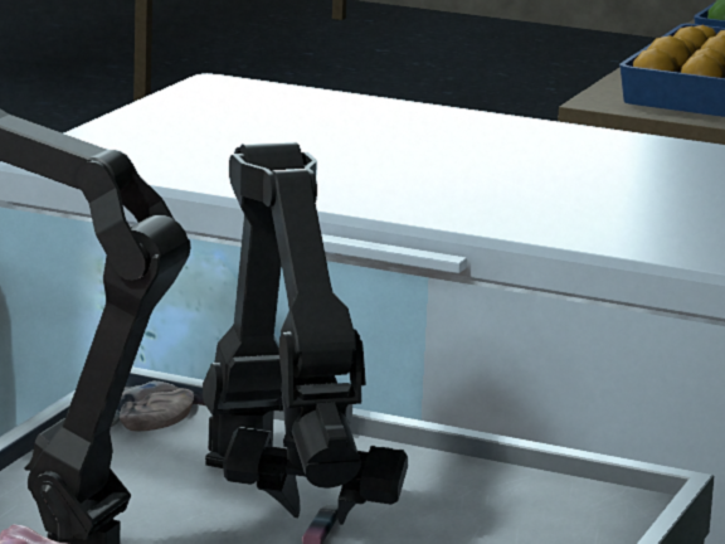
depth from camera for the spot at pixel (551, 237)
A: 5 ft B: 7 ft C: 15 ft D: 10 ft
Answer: D
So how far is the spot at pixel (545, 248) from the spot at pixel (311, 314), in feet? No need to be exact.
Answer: 2 ft
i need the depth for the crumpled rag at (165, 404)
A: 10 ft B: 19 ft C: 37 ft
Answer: A
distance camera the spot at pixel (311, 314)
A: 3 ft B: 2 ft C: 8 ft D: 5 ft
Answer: C
